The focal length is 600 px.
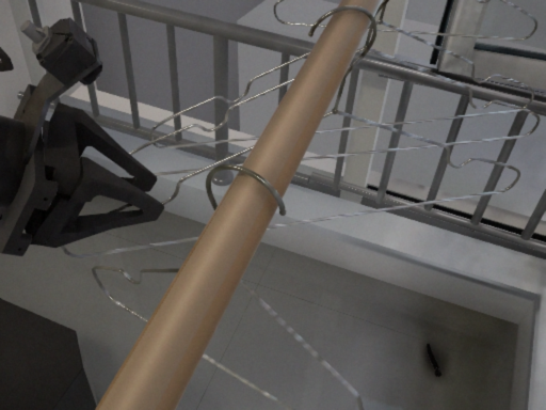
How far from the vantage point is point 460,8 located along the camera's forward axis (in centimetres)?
109.3

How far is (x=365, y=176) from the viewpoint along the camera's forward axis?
1592 mm

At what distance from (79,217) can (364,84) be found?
108.9 centimetres

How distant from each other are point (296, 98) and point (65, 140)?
15.9 cm

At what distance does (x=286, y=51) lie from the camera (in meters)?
1.332

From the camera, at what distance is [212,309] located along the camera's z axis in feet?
0.763

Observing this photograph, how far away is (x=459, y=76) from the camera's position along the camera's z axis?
1.248 meters

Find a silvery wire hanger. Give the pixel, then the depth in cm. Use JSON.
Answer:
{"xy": [472, 72], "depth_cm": 59.4}

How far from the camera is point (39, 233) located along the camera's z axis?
0.387 metres

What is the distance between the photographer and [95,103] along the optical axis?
5.518 feet

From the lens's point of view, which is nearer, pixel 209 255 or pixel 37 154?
pixel 209 255

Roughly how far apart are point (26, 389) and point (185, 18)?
0.846 meters

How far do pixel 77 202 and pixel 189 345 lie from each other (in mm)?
190

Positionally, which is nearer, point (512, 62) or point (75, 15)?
point (512, 62)

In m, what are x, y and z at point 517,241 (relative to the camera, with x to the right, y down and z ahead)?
(0.593, 0.089, 1.461)

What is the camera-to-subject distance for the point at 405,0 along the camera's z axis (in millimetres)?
1237

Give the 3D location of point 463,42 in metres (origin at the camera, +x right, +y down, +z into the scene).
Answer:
(0.358, -0.306, 1.136)

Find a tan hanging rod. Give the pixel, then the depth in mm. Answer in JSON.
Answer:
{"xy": [174, 335], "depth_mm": 219}

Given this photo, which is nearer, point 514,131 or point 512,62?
point 512,62
